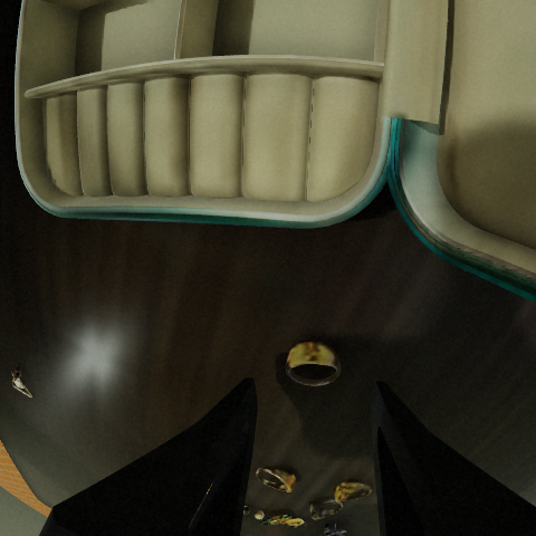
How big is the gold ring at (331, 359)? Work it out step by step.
Physical size: about 1.9 cm
Edges: (286, 364), (340, 364)
Size in the image = 340 - 286 = 54 px
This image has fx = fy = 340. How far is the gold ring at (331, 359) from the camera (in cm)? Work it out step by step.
Distance from the camera = focal length * physical size / size in the image = 340 * 1.9 / 54 = 12.0 cm
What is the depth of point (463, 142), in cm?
6.4
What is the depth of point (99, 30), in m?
0.068
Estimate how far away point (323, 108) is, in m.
0.065
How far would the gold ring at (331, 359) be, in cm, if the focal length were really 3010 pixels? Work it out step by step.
Distance from the camera = focal length * physical size / size in the image = 3010 * 1.9 / 54 = 105.9 cm
